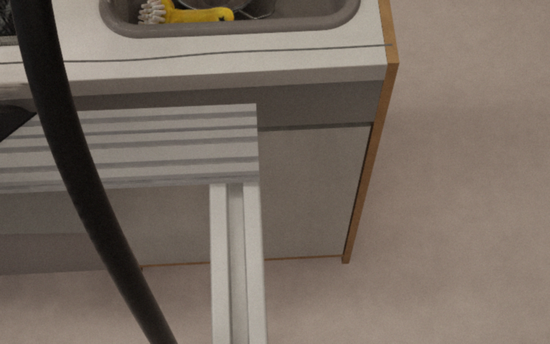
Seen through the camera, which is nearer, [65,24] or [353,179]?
[65,24]

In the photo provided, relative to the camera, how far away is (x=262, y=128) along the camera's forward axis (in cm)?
76.5

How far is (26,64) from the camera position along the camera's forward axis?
0.715 ft

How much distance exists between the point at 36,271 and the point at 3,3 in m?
0.515

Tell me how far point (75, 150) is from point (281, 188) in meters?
0.656

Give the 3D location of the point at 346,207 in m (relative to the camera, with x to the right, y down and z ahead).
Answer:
(0.092, 0.045, 0.947)

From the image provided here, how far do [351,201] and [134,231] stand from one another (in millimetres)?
289

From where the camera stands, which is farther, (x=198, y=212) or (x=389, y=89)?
(x=198, y=212)

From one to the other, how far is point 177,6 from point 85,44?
12.7cm

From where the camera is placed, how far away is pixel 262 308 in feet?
1.741

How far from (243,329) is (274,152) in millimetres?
301

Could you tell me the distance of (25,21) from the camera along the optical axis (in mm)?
212

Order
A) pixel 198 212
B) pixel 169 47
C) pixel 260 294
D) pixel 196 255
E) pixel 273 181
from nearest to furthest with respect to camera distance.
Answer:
pixel 260 294 < pixel 169 47 < pixel 273 181 < pixel 198 212 < pixel 196 255

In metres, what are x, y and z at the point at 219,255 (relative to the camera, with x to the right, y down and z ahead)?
(-0.041, 0.062, 0.549)

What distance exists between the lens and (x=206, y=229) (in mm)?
987

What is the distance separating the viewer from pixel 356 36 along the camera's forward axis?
2.229ft

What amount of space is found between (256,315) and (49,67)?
1.121 feet

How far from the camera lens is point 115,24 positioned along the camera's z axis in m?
0.677

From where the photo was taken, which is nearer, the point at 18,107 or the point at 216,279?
the point at 216,279

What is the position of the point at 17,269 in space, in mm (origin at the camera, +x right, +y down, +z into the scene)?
(-377, 143, 1082)

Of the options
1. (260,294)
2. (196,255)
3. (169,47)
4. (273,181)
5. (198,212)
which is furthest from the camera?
(196,255)

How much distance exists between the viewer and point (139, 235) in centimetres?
99.1

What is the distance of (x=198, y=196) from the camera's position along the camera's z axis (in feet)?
2.932
